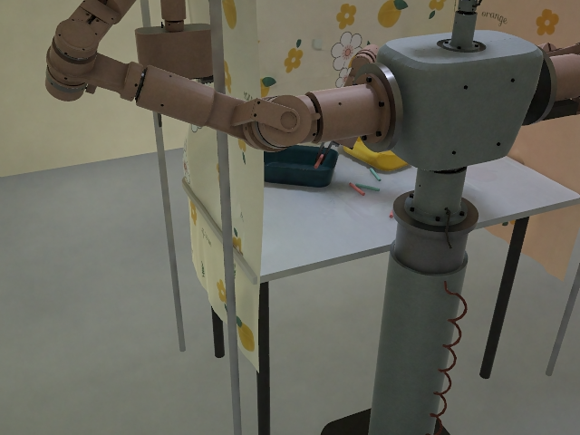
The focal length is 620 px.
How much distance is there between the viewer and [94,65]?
40.52 inches

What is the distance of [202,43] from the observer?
3.971 feet

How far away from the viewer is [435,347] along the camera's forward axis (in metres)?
1.462

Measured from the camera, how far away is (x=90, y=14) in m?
0.996

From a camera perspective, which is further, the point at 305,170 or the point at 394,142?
the point at 305,170

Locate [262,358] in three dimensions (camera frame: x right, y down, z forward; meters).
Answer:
(-0.075, 0.385, 1.690)

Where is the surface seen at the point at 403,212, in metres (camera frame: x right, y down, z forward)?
(0.248, -0.011, 1.349)

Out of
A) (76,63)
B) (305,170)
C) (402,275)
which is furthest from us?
(305,170)

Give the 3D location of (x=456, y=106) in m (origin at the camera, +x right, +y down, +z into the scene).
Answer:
(0.300, -0.200, 1.116)

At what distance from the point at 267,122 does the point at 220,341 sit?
137.7 centimetres

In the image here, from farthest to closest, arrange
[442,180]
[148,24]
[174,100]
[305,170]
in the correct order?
[305,170] > [148,24] > [442,180] > [174,100]

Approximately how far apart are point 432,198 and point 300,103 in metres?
0.416

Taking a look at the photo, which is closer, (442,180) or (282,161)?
(442,180)

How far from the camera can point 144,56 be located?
118.2 cm

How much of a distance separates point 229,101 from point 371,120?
0.843ft

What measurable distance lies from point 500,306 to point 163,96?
1.418 m

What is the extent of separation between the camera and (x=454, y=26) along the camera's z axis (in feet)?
3.767

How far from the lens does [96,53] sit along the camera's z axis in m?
1.006

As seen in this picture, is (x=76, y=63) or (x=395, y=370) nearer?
(x=76, y=63)

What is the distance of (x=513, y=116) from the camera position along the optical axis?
1.187 meters

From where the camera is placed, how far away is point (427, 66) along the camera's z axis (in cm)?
107.4

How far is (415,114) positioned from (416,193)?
254 mm

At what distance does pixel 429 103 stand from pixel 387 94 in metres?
0.076
